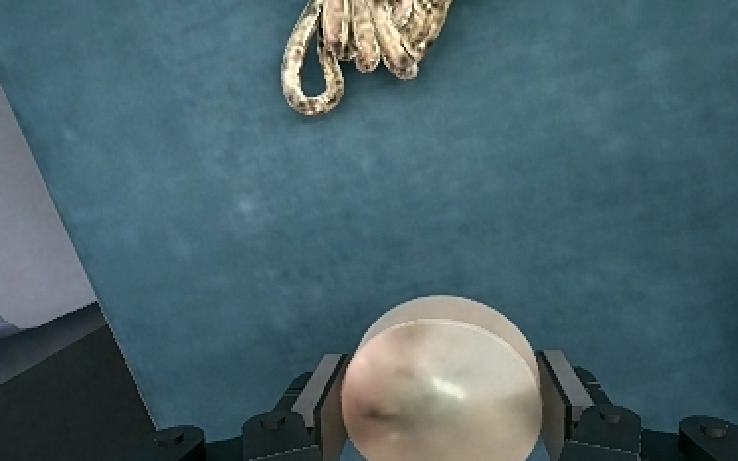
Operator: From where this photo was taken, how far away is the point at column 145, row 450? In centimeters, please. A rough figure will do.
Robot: About 10cm.
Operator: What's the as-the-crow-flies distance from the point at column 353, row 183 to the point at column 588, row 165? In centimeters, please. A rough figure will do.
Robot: About 9cm.
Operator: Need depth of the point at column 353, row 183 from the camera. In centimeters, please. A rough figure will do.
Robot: About 20cm.
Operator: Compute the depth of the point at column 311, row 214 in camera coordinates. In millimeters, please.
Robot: About 206mm.
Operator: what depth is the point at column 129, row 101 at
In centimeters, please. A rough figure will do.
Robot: About 21cm.
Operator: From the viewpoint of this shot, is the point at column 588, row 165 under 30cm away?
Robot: Yes.
